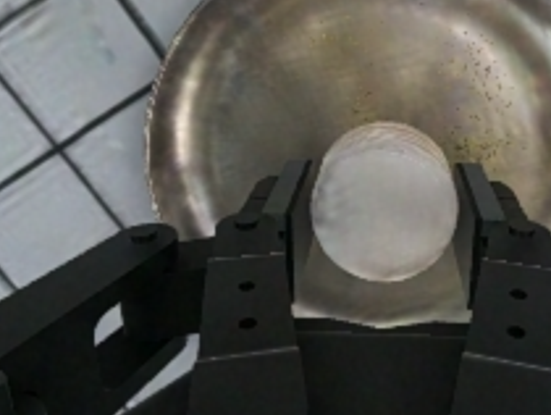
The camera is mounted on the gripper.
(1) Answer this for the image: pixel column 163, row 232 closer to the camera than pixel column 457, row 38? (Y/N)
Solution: Y
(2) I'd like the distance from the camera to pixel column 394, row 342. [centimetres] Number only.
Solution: 8.2
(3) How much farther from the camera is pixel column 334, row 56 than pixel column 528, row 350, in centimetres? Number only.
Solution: 9.3
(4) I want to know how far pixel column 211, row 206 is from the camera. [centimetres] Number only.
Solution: 18.9
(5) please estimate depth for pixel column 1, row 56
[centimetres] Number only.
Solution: 18.4
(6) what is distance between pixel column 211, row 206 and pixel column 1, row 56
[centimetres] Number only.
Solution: 7.7
